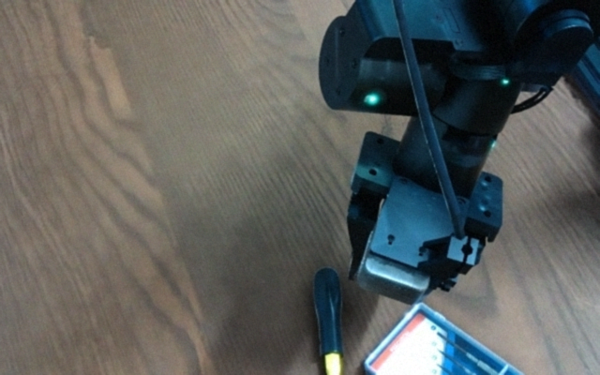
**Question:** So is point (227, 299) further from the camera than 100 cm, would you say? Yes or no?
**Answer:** no

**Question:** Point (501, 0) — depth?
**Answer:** 59.3 cm

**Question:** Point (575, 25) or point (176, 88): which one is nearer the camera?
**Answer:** point (575, 25)

